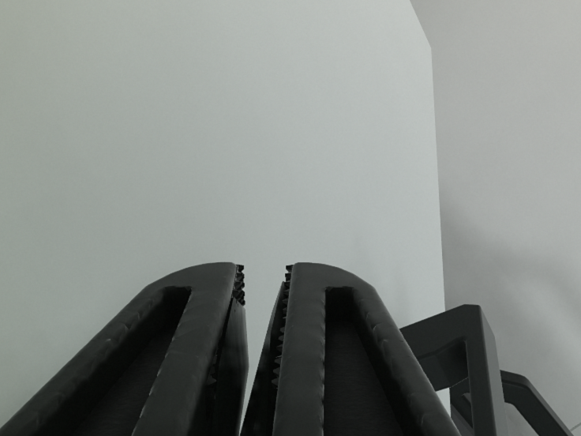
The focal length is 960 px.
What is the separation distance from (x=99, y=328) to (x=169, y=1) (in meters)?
0.09

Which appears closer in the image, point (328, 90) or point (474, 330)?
point (474, 330)

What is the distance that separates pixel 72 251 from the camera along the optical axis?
12.0 centimetres

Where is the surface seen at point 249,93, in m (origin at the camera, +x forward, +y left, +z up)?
(0.220, 0.009, 0.029)

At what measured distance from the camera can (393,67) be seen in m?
0.47

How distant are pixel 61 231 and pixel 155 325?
0.04 meters

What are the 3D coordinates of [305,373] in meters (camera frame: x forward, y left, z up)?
(0.064, -0.001, -0.010)

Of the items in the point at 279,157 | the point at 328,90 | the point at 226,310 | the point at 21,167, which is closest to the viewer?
the point at 226,310

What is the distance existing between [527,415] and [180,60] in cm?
66.7

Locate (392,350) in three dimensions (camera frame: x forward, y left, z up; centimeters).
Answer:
(6.7, -0.7, -0.9)

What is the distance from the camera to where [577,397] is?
950 millimetres

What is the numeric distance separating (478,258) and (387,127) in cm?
54.5

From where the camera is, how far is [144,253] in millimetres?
139

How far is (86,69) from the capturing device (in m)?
0.14

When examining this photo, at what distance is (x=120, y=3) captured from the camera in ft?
0.55

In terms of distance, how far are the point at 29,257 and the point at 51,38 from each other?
41 millimetres

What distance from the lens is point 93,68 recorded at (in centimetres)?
14.7

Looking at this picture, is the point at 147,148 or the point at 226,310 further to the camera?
the point at 147,148

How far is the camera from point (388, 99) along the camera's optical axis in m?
0.42

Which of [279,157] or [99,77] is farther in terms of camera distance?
[279,157]

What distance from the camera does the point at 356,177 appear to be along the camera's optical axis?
29.2 cm

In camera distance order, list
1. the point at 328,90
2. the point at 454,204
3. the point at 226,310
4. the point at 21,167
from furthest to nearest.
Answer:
the point at 454,204
the point at 328,90
the point at 21,167
the point at 226,310

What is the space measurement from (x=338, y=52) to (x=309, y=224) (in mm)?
138
